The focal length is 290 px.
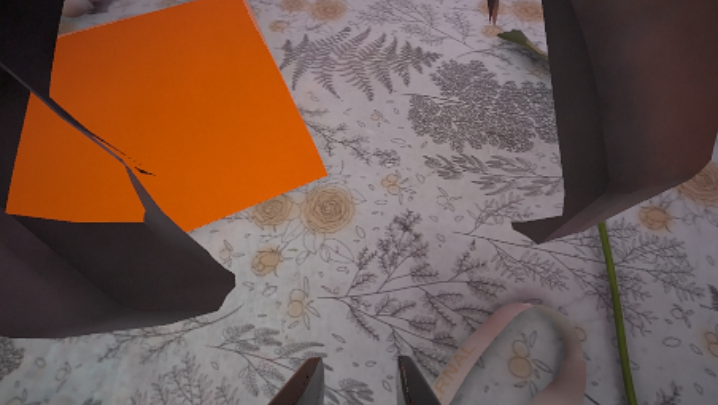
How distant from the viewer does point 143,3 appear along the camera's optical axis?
347 mm

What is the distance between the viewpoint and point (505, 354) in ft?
0.551

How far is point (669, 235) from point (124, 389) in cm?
36.1

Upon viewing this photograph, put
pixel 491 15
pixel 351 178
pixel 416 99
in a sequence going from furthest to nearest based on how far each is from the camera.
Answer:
pixel 416 99 → pixel 351 178 → pixel 491 15

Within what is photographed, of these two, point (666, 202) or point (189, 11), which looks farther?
point (189, 11)

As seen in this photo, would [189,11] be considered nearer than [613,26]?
No

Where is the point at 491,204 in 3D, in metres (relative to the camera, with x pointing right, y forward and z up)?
(0.098, 0.210, -0.001)

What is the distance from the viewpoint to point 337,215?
0.216 metres

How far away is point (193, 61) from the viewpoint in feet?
0.974

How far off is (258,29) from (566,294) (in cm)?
36.2

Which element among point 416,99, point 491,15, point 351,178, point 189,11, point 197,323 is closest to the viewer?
point 491,15

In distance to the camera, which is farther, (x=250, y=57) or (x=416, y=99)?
(x=250, y=57)

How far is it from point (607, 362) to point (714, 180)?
0.170 m

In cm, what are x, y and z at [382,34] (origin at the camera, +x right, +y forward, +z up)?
(2.5, 30.0, 17.2)

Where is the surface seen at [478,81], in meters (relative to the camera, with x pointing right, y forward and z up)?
(0.111, 0.263, 0.110)

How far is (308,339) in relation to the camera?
18.1 cm

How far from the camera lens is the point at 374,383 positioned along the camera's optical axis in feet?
0.550

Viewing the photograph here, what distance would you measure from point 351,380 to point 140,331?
136 mm

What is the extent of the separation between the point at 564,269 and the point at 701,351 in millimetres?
82

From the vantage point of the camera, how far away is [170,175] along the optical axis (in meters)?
0.240

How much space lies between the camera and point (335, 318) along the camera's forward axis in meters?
0.185

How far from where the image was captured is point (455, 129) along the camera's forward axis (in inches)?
9.51

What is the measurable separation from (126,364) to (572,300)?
0.908 feet
